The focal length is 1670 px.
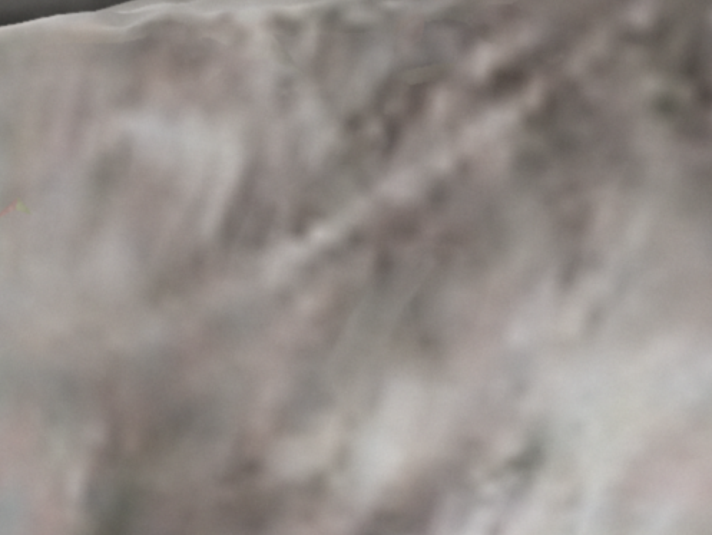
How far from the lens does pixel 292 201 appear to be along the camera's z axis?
181mm

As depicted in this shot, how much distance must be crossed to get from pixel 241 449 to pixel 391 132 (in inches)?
1.60

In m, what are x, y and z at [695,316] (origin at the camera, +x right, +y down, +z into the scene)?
(0.038, 0.005, 0.187)

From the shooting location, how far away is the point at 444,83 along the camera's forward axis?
0.18 meters

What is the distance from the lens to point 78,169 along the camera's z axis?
0.18 m

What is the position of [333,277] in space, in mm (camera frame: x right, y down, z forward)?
(-3, 1, 183)

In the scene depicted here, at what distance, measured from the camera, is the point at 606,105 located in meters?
0.18

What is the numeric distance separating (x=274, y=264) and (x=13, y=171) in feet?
0.10

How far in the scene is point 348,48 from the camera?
0.18 metres

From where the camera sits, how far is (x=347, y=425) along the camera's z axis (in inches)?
7.51

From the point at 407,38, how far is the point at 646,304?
0.130ft

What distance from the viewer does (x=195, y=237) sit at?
18.3cm

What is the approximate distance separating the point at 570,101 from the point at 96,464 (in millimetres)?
68

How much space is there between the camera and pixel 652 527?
20.0 centimetres

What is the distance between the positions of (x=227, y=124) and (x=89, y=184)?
0.02 metres

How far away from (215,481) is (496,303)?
0.04 metres

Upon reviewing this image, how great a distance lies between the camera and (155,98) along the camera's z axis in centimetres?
18.4

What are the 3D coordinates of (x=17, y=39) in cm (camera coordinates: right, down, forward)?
(-3.8, -2.6, 18.9)
